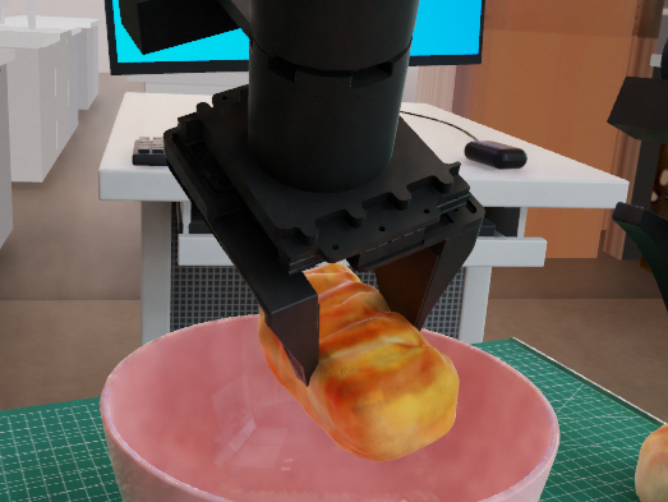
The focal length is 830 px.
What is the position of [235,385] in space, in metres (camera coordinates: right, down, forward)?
(-0.054, 0.074, 0.458)

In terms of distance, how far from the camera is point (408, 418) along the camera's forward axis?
0.335 meters

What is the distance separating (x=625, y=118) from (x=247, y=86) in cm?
19.4

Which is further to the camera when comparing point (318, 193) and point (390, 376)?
point (390, 376)

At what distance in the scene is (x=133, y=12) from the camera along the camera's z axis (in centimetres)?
33.5

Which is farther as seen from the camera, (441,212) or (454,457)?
(454,457)

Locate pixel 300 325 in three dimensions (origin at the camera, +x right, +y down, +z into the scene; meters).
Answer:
(-0.013, 0.028, 0.318)

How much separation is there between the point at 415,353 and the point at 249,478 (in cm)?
15.4

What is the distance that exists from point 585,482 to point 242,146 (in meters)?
0.320

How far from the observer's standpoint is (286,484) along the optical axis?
451 millimetres

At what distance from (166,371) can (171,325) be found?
107.5cm

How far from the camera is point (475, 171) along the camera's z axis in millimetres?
1241

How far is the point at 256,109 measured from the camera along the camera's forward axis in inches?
11.76

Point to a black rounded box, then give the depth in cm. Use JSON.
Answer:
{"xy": [501, 155], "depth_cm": 124.9}

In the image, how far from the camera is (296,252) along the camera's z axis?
0.298m

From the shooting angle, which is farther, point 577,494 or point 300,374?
point 577,494

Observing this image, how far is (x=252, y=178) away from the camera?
0.313 meters

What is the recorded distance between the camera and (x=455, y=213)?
0.332m
